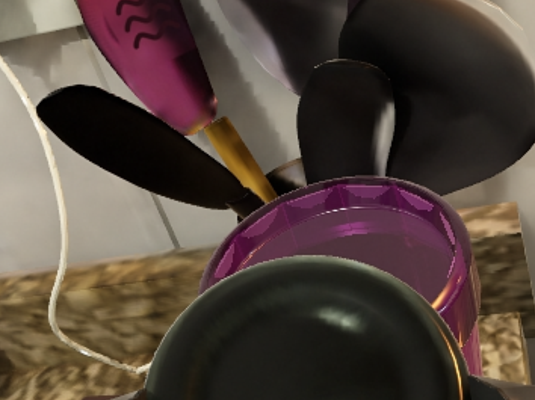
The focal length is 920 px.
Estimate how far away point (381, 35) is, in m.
0.324
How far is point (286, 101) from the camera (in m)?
0.501
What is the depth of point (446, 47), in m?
0.319
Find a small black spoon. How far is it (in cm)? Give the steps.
Position in the image: (334, 103)
Edge pixels: (296, 125), (394, 113)
Apparent size = sqrt((394 - 296)^2 + (125 - 113)^2) = 99 px
Real size ≈ 3.9 cm
Distance from the camera = focal length * real size / apparent size = 920 * 3.9 / 99 = 36.2 cm
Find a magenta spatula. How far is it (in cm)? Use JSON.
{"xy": [145, 18], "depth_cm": 44.7}
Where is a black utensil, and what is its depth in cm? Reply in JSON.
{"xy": [95, 110], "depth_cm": 32.7}
